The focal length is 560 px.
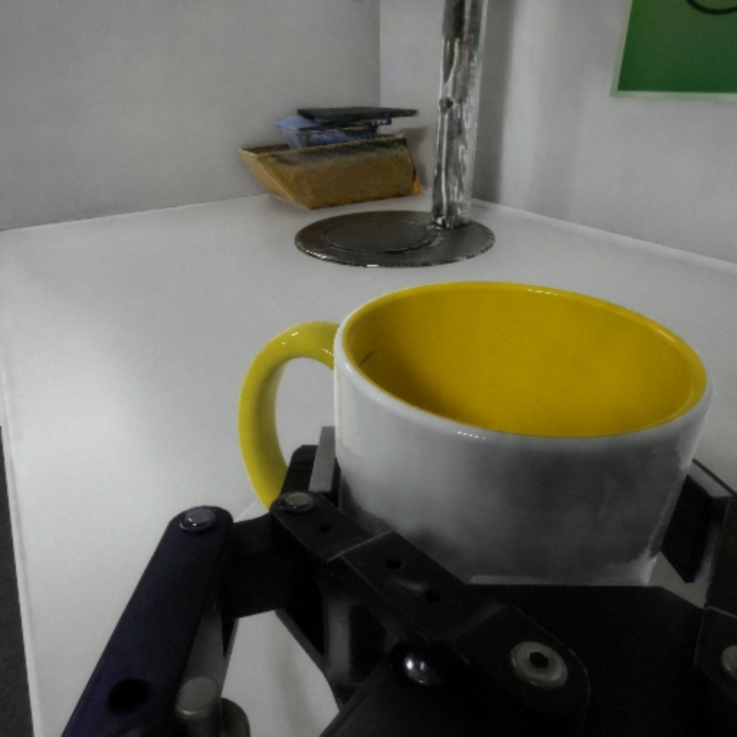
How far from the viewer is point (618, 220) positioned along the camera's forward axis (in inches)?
23.29

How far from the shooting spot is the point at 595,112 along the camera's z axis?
22.83 inches

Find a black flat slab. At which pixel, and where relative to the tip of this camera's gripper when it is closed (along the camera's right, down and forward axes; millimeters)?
(387,112), offset (-7, -360, 565)

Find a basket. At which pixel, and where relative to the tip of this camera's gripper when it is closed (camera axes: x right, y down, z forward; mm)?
(389, 154), offset (-5, -309, 575)

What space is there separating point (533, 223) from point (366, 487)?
1.999 feet

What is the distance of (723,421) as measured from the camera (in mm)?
297

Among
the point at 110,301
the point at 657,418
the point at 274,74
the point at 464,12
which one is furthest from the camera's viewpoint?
the point at 274,74

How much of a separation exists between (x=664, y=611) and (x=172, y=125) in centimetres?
79.8

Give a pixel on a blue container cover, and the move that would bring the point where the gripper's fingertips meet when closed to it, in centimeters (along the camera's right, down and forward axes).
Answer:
[291,123], offset (-13.3, -34.2, 55.5)

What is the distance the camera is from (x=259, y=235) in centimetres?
63.7

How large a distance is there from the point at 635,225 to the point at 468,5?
0.274 metres

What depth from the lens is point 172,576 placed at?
0.091 metres

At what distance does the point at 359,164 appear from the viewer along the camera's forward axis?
730 mm

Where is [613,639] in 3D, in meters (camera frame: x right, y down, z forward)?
(0.036, 0.040, 0.082)

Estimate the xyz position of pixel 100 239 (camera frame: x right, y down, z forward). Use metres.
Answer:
(-0.306, -0.147, 0.633)

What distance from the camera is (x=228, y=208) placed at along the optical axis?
0.761 meters

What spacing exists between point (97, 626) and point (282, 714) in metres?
0.081

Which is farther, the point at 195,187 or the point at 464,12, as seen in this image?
the point at 195,187

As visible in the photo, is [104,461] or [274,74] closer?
[104,461]

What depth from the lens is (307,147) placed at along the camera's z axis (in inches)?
27.54
